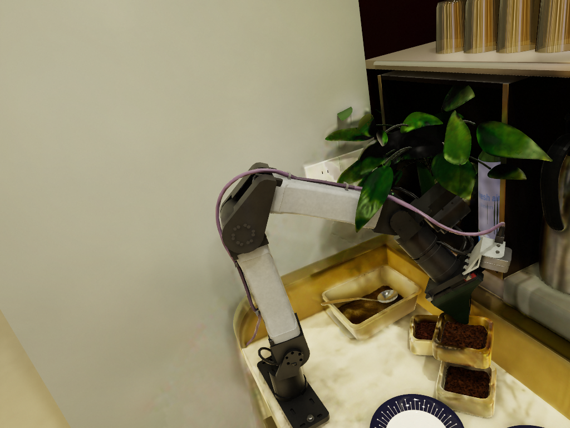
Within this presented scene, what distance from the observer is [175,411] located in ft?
3.445

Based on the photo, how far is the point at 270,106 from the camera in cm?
89.3

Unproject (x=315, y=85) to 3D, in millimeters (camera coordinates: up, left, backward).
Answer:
(277, -67, -917)

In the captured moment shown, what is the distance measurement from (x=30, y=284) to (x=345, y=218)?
62.2 cm

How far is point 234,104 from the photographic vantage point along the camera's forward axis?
2.830ft

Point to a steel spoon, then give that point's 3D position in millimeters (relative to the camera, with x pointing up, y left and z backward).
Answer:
(392, 294), at (-196, -262, -1036)

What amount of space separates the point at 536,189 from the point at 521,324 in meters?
0.231

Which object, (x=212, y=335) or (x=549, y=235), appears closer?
(x=549, y=235)

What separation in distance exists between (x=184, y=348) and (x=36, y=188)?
1.582 feet

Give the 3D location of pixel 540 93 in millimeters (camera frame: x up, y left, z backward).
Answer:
(182, -388, -645)

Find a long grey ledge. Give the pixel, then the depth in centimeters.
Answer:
(518, 290), 73.6 centimeters

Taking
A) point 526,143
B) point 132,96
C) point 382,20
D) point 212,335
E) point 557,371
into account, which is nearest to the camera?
point 526,143

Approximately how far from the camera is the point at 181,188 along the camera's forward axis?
87.6 cm

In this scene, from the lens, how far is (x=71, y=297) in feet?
2.827

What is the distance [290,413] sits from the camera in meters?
0.771

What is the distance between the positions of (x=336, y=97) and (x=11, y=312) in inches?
31.41

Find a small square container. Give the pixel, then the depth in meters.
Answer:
[472,345], 0.717 meters

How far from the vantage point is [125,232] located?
861 mm

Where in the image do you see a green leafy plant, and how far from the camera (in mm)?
(441,144), 753 mm

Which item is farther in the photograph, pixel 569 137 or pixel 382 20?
pixel 382 20

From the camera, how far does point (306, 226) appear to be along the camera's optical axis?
1.025 m
